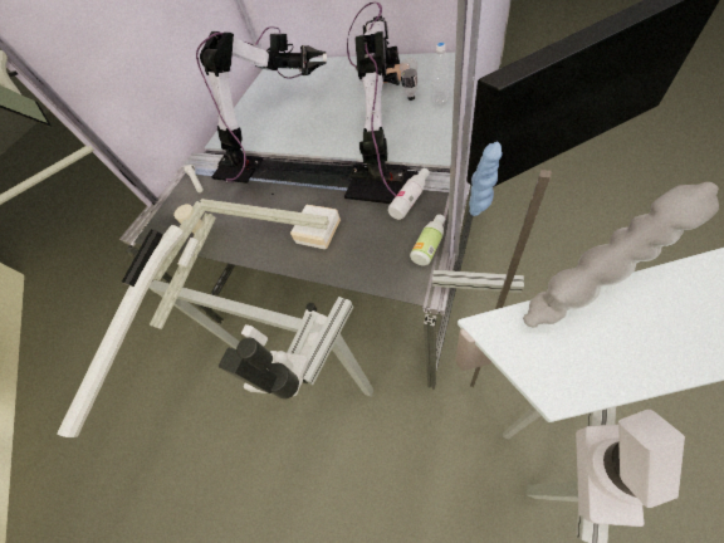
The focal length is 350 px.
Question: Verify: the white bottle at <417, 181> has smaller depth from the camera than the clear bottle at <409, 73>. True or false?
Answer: True

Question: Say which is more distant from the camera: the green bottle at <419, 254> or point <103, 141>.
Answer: Point <103, 141>

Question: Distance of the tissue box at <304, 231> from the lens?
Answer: Approximately 3.6 ft

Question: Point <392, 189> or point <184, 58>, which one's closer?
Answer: Point <392, 189>

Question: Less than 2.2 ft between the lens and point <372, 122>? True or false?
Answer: False

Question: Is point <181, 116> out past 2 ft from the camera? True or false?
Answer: True

